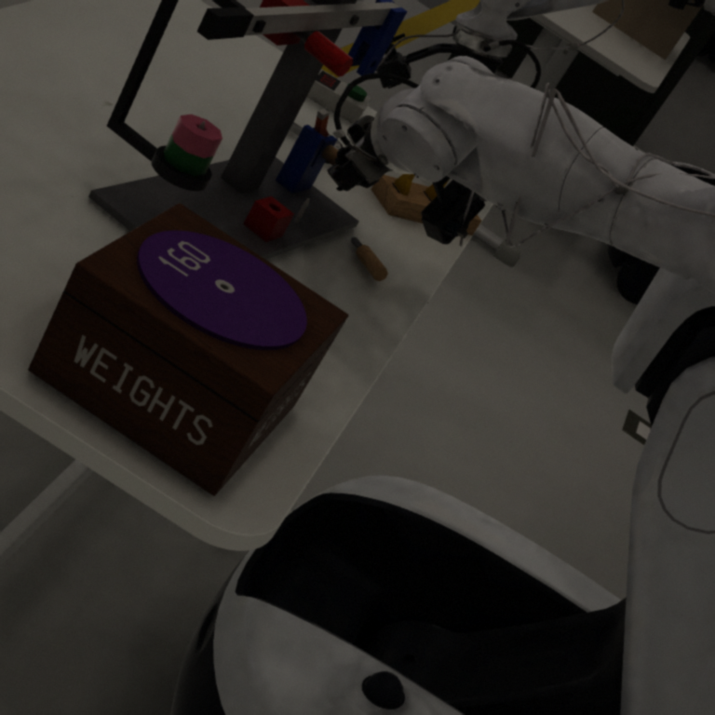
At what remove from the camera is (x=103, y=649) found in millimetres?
1686

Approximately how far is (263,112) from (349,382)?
0.324m

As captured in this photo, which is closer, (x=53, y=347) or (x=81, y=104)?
(x=53, y=347)

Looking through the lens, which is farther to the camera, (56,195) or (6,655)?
(6,655)

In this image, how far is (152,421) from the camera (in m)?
0.918

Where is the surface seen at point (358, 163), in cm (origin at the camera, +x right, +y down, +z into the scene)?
(0.1, -19.6, 126.3)

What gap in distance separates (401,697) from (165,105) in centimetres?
71.6

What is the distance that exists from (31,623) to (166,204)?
704mm

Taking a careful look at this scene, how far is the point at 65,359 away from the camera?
0.921m

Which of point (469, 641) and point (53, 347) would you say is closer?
point (53, 347)

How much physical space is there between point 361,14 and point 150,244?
43.0cm

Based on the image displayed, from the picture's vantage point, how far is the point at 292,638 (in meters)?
1.381

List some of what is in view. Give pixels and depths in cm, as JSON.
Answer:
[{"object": "case", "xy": [175, 373], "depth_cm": 89.6}, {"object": "disc", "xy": [265, 301], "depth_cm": 96.8}, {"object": "green weight", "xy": [198, 164], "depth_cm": 114.5}, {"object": "pink weight", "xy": [195, 142], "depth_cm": 113.0}, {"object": "rig", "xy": [252, 205], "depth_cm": 132.7}, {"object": "red cylinder", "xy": [344, 60], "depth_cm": 116.4}]

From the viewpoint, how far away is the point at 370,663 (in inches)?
54.30

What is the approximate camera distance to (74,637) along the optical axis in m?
1.678

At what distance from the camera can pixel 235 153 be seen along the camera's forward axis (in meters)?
1.326

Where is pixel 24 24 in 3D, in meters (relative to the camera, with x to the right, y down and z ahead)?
(-0.382, -0.382, 1.434)

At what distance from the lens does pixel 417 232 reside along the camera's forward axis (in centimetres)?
151.4
